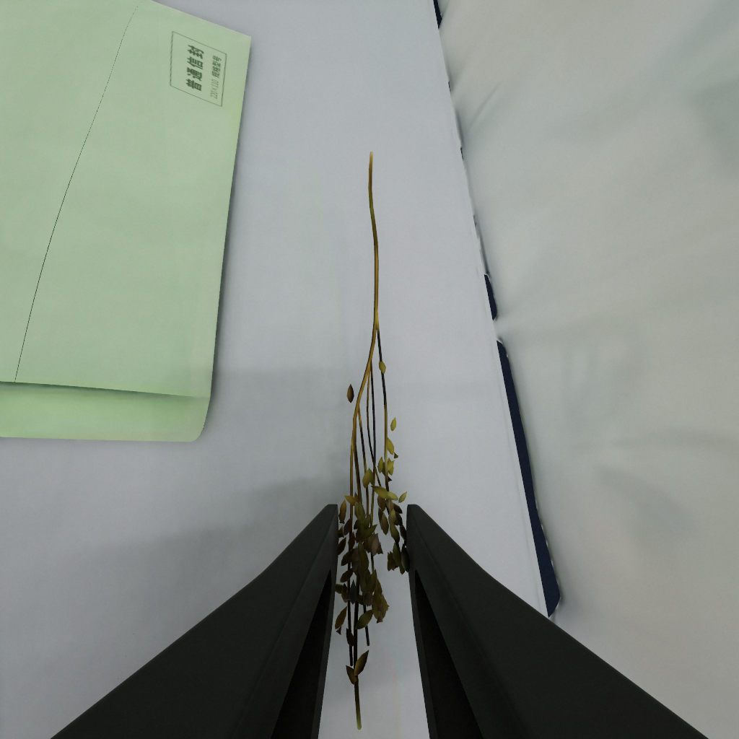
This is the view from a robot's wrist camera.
1. Find out if the spot at pixel (289, 439) is farther than 2in from the camera
Return a boolean.
True
2. Which one is more in the foreground, the spot at pixel (42, 572) or the spot at pixel (291, 219)?
The spot at pixel (42, 572), I think.
3. Please tell me the depth of the dried flower sprig near (348, 597) as seen from the camera. [inches]
It's about 2.7in away.
4. Give me the direct distance from the spot at pixel (42, 227) to the dried flower sprig near (348, 597). [inches]
~6.5in
5. which is nearer, the spot at pixel (508, 603) or the spot at pixel (37, 187)
The spot at pixel (508, 603) is closer to the camera.
6. What distance is the spot at pixel (42, 227) from the camera at, in inches?
4.1in.
7. Give me the depth of the spot at pixel (454, 437). [inches]
About 6.0in from the camera.
8. Give an estimate of the distance between the spot at pixel (37, 187) and the spot at pixel (42, 572). [inches]
Somewhere around 5.6in.
